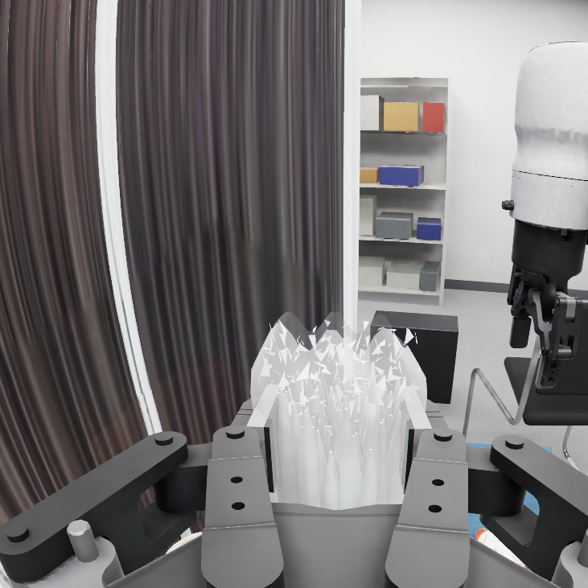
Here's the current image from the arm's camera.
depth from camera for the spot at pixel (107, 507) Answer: approx. 3.2 inches
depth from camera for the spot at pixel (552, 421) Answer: approx. 47.2 inches
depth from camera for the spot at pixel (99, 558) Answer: approx. 2.8 inches
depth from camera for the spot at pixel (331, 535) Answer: approx. 2.8 inches
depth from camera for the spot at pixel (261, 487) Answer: approx. 3.1 inches
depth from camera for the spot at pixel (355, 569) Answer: approx. 2.5 inches
